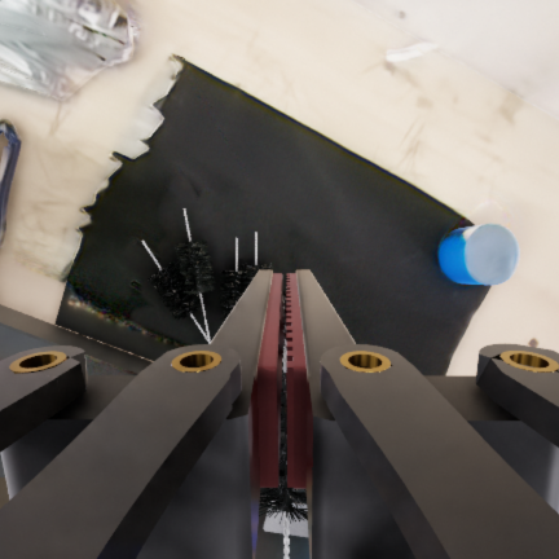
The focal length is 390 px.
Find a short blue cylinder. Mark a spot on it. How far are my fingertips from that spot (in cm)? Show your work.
Where the fingertips would meet: pixel (284, 306), depth ≈ 12.6 cm
Short blue cylinder: pixel (460, 250), depth ≈ 31.2 cm
Ahead = object depth − fingertip depth = 31.2 − 12.6 = 18.6 cm
Right of the fingertips ≈ 14.2 cm
Down from the fingertips ≈ -3.2 cm
Total distance = √(ahead² + right² + down²) = √(18.6² + 14.2² + (-3.2)²) = 23.6 cm
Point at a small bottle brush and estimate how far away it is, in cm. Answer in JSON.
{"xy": [174, 284], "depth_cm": 30.0}
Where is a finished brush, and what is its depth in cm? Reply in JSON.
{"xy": [230, 300], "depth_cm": 29.8}
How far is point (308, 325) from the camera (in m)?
0.07
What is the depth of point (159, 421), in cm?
3.5
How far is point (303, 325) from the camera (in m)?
0.07
